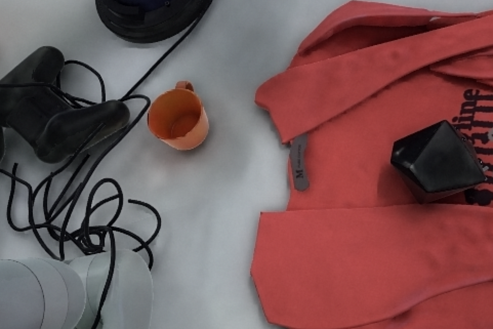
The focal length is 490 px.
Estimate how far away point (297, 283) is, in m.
0.449
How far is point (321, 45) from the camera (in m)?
0.515
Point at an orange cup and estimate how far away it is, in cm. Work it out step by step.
Pixel: (173, 120)
Edges: (161, 94), (198, 144)
Size in pixels = √((198 − 161)² + (144 − 94)²) = 62 px
Physical size ≈ 6.5 cm
Distance from the camera = focal length × physical size / size in pixels = 490 × 6.5 / 62 = 51.4 cm
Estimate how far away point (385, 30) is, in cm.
50.9
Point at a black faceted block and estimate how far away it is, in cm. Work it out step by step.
Pixel: (448, 165)
Edges: (405, 184), (470, 141)
Size in pixels = √((470 − 405)² + (184 − 141)²) = 78 px
Physical size ≈ 6.6 cm
Distance from the camera = focal length × physical size / size in pixels = 490 × 6.6 / 78 = 41.5 cm
